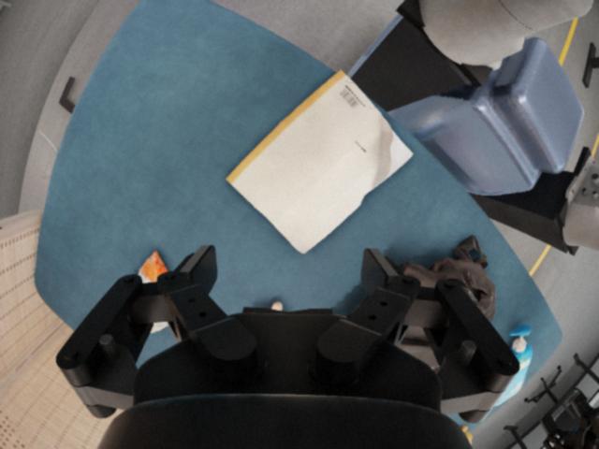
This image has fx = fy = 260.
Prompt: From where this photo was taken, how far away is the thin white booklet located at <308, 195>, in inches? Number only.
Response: 13.3

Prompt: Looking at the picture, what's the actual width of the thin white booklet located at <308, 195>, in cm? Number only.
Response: 14.8

